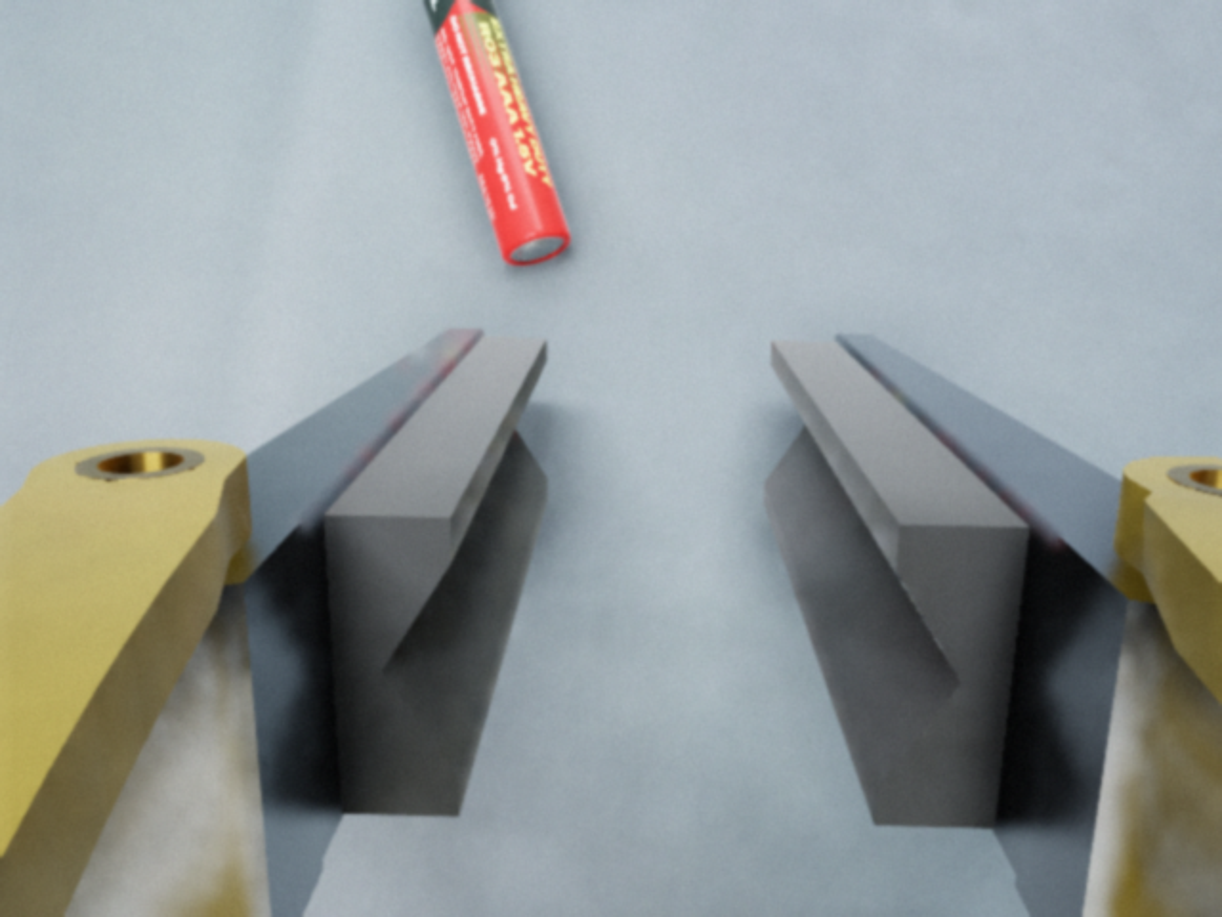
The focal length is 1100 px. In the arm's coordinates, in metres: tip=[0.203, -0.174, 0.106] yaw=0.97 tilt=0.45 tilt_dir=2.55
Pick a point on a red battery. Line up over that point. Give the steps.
Red battery: pixel (480, 52)
Going straight down, the gripper lands at: (654, 463)
Error right in the image ~ -0.026 m
Error up in the image ~ 0.057 m
Image right, in the arm's axes = (cos(yaw), sin(yaw)) = (cos(0.97), sin(0.97)) = (0.565, 0.825)
Image up, in the arm's axes = (-sin(yaw), cos(yaw)) = (-0.825, 0.565)
Move = error right * image right + error up * image up = -0.026 * (0.565, 0.825) + 0.057 * (-0.825, 0.565) = (-0.062, 0.011) m
Target = tip + move = (0.203, -0.174) + (-0.062, 0.011) = (0.141, -0.163) m
Distance to move = sqrt((-0.062)**2 + 0.011**2) = 0.063 m
Lined up before the move (within 0.02 m)? 0.063 >= 0.02, so no
